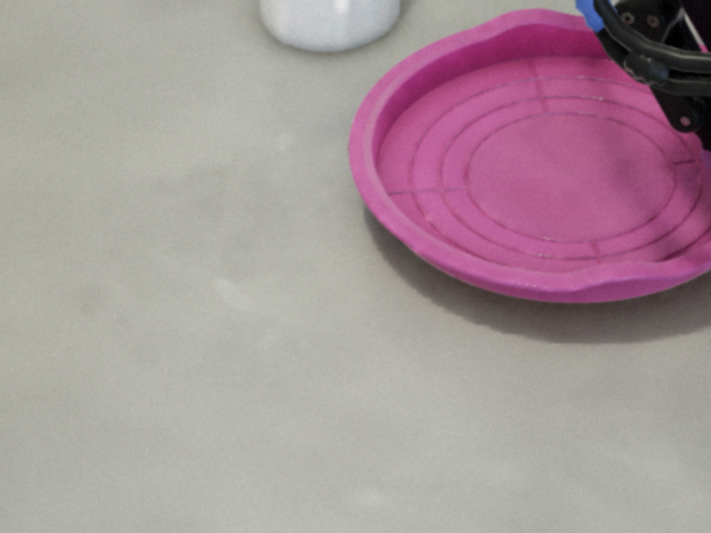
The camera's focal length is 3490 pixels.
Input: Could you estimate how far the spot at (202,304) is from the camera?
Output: 1.4 m
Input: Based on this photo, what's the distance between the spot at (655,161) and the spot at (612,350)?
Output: 0.1 m
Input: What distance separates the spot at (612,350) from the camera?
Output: 1.4 m
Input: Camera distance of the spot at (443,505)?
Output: 1.3 m
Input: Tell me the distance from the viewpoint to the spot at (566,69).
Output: 1.5 m
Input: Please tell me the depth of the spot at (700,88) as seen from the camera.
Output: 1.2 m
